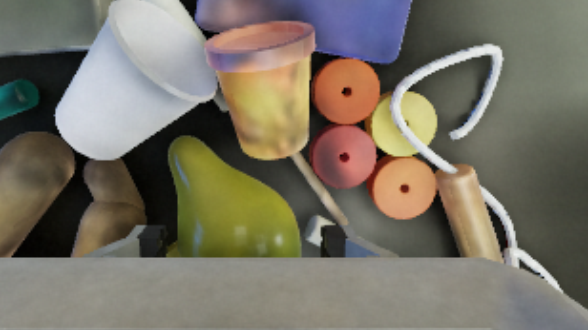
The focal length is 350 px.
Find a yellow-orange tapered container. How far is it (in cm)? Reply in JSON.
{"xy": [279, 84], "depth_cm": 14.5}
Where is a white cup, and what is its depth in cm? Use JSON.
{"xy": [147, 56], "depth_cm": 18.1}
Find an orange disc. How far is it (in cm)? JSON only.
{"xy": [327, 79], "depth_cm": 18.7}
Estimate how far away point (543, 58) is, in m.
0.20
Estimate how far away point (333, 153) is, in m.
0.19
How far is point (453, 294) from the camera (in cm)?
10.7
